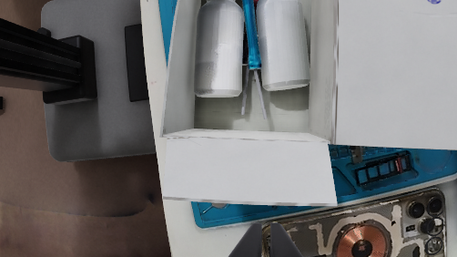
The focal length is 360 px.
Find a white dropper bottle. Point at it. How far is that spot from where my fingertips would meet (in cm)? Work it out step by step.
Where the fingertips would meet: pixel (266, 237), depth ≈ 11.2 cm
White dropper bottle: pixel (271, 15), depth ≈ 24.8 cm
Forward = object depth - fingertip depth = 24.8 - 11.2 = 13.6 cm
Right of the fingertips ≈ 0.3 cm
Down from the fingertips ≈ -10.7 cm
Straight-line distance = sqrt(forward^2 + right^2 + down^2) = sqrt(13.6^2 + 0.3^2 + (-10.7)^2) = 17.3 cm
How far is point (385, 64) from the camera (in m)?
0.18
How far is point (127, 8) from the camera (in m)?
0.88
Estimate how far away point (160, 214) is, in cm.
106.3
